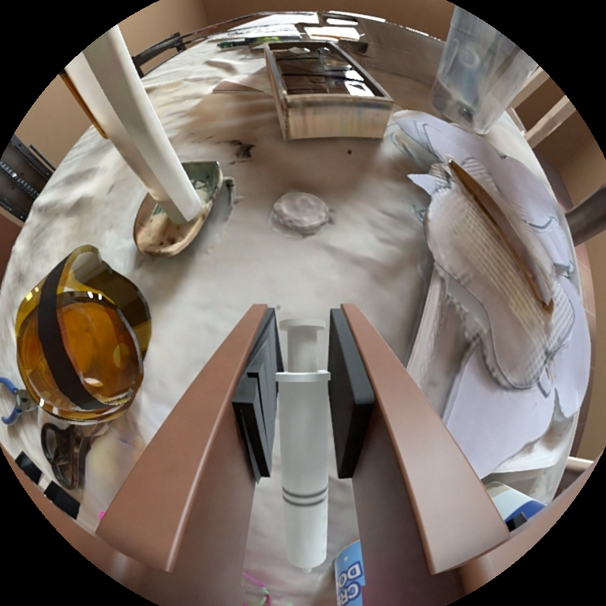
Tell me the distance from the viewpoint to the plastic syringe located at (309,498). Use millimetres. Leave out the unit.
52
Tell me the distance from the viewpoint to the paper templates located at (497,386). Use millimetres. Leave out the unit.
90
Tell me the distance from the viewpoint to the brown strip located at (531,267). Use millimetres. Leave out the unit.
102
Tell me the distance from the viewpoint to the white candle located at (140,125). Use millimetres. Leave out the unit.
57
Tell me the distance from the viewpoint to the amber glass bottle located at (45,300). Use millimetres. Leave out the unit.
46
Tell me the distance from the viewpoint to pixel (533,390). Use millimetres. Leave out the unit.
88
